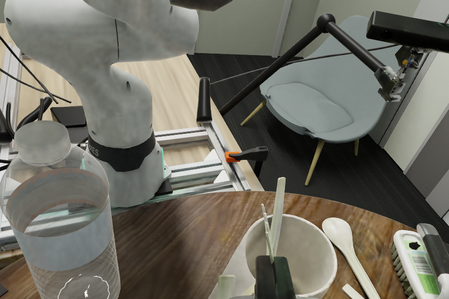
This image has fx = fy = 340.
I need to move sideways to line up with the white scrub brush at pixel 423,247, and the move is 7.8 inches to the right.
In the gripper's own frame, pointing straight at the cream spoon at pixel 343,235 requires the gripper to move down.
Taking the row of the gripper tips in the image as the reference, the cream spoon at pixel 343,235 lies above it.
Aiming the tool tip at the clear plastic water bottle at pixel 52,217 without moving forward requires 5.0 inches to the left and 0.1 inches up.
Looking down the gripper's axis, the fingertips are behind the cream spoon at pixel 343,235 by 10.6 inches.
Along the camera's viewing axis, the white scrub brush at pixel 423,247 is 16.2 inches out.
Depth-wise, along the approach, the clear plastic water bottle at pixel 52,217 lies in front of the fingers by 2.5 inches.
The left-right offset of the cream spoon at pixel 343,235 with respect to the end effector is 4.2 inches to the right.
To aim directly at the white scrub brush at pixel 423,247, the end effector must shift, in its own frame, down.
